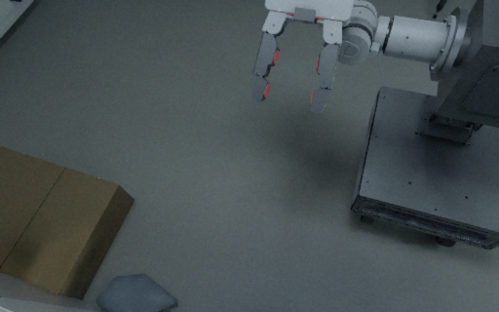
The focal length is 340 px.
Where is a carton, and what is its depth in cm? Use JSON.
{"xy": [57, 228], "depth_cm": 149.1}
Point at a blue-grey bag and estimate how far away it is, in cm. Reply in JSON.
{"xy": [120, 288], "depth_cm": 144.9}
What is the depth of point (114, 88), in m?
2.112
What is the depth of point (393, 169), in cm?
125.6
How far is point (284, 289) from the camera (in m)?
1.482
